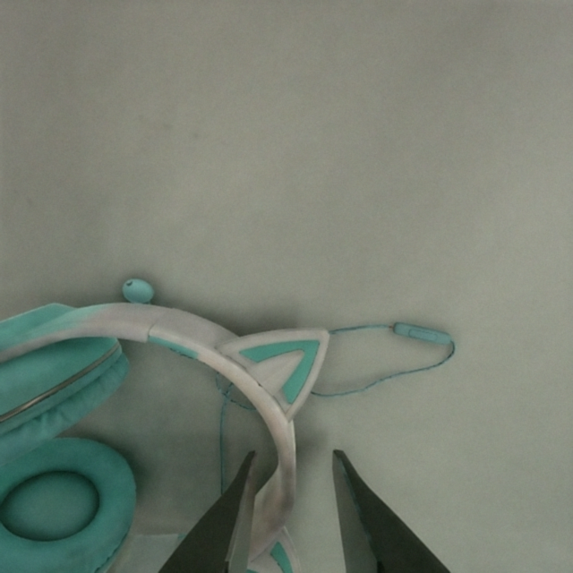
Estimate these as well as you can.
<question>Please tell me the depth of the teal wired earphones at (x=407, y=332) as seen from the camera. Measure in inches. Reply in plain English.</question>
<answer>Looking through the camera, the teal wired earphones at (x=407, y=332) is about 5.6 inches away.</answer>
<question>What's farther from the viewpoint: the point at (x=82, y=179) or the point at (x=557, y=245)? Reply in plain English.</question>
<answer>Of the point at (x=82, y=179) and the point at (x=557, y=245), the more remote from the camera is the point at (x=82, y=179).</answer>
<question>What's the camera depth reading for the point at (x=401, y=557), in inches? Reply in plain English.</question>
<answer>The depth of the point at (x=401, y=557) is 3.5 inches.</answer>
